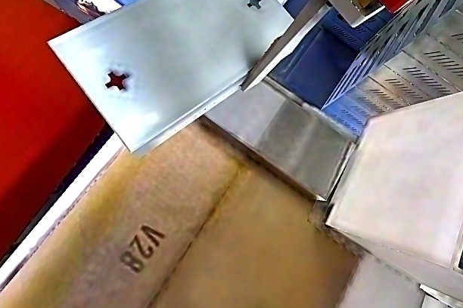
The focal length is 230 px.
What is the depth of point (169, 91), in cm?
15.8
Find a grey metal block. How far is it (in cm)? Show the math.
Position in the image: (284, 127)
Endpoints: (259, 162), (299, 105)
Apparent size = √((299 − 259)² + (162 − 105)²) = 70 px
Real size ≈ 8.1 cm
Distance from the camera = focal length × real size / apparent size = 230 × 8.1 / 70 = 26.6 cm
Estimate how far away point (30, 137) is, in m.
0.549
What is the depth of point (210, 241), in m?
0.263
